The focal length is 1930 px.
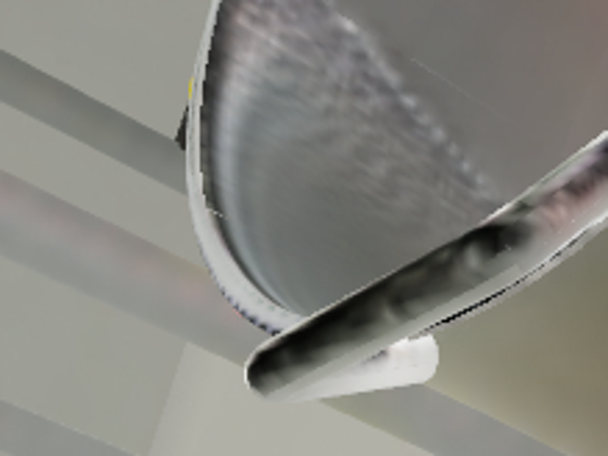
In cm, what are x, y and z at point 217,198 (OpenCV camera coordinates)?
(-2.6, -0.9, 59.9)

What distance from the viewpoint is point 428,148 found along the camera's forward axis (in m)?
0.69

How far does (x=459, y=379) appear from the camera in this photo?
512 millimetres

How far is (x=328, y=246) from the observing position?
2.048ft

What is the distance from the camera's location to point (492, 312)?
46.6 cm

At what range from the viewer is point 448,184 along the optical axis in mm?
685

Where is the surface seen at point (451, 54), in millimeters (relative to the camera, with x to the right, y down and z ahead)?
(53, -63, 697)

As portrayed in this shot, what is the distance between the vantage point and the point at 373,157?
0.67 metres

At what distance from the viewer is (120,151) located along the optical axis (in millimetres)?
1606

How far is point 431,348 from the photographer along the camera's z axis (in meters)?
0.47

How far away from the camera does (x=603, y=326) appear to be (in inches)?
18.36
